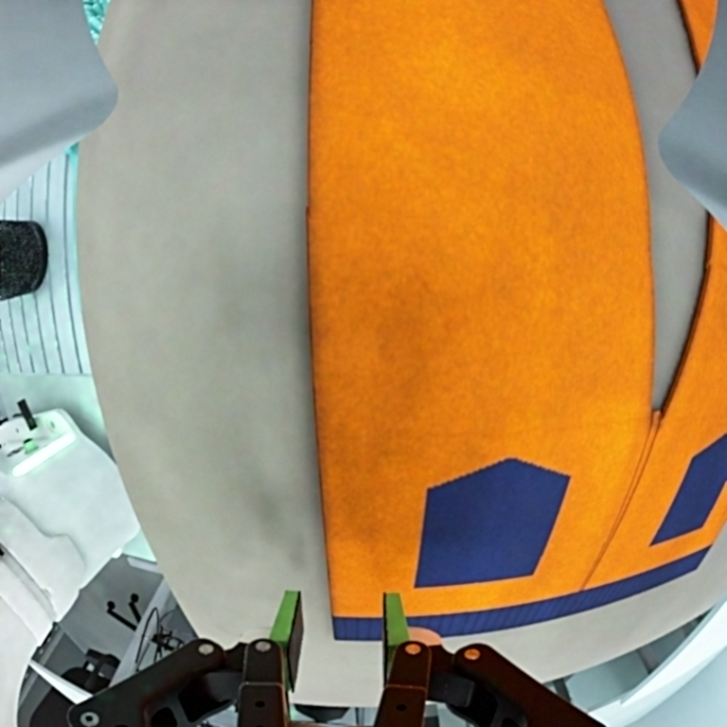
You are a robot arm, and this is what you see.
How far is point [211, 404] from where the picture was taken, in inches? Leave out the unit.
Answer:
5.2
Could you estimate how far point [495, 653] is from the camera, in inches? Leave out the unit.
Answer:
3.1
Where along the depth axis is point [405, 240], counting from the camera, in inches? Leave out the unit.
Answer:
4.3
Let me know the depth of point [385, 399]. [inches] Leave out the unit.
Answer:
5.0
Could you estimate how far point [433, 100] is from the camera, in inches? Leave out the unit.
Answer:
3.7
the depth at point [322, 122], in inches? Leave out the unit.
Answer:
3.9
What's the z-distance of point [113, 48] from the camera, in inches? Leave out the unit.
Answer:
3.4
